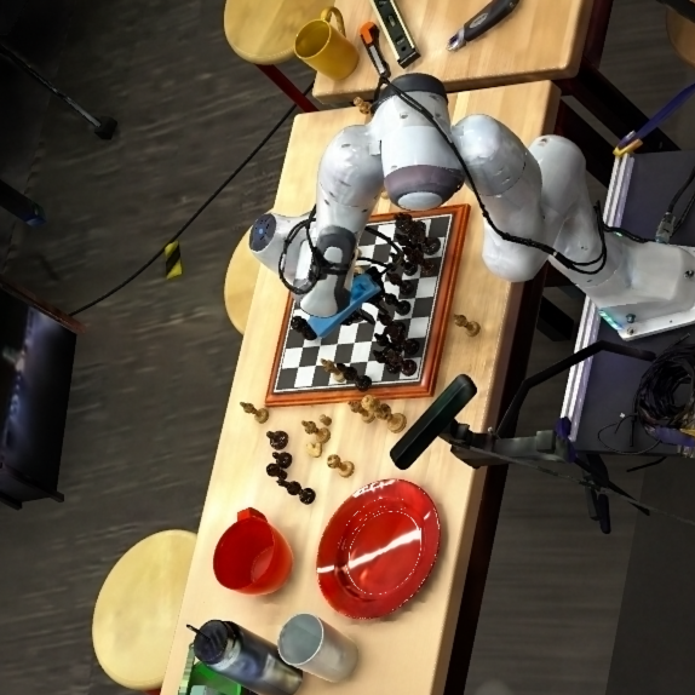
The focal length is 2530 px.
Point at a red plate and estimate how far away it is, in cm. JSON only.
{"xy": [380, 524], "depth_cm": 441.6}
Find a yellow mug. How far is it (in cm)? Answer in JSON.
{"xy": [325, 52], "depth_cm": 483.6}
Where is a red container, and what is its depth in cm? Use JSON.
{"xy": [253, 559], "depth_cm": 455.7}
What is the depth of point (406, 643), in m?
4.287
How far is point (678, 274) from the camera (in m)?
4.274
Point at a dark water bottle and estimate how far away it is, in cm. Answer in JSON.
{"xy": [262, 676], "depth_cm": 430.6}
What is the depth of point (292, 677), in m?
4.359
